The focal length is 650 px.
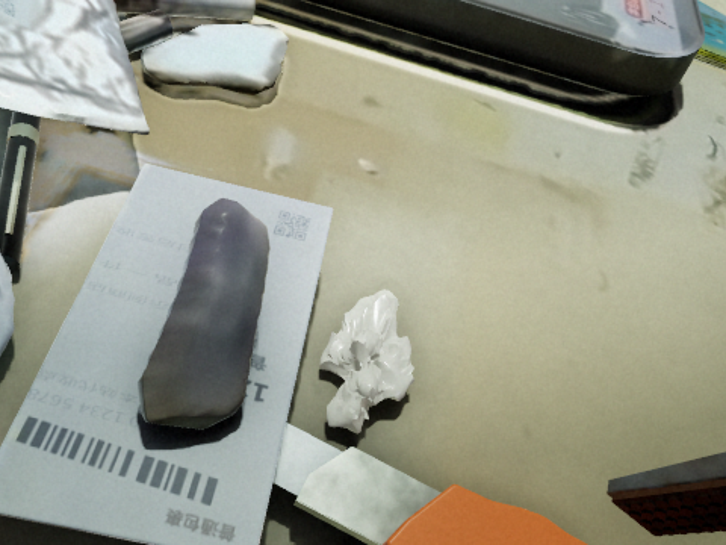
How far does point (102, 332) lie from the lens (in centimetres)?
18.7

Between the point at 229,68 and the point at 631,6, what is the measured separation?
22.4 cm

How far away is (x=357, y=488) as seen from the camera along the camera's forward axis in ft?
0.616

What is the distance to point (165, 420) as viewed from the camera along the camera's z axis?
16.6 cm

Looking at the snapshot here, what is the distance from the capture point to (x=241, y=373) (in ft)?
0.578

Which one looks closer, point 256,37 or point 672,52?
point 256,37

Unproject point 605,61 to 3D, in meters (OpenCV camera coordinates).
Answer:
(0.124, -0.108, 0.333)

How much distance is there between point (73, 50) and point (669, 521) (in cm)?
25.5

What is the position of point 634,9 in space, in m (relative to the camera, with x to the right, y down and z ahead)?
(0.149, -0.144, 0.355)

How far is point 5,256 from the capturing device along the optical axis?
21.4 cm

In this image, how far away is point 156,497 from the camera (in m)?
0.163

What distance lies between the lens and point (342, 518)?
0.596 ft

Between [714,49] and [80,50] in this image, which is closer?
[80,50]

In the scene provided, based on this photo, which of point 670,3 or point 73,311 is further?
point 670,3

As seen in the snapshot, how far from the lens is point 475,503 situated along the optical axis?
7.35 inches

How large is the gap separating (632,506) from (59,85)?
0.233m
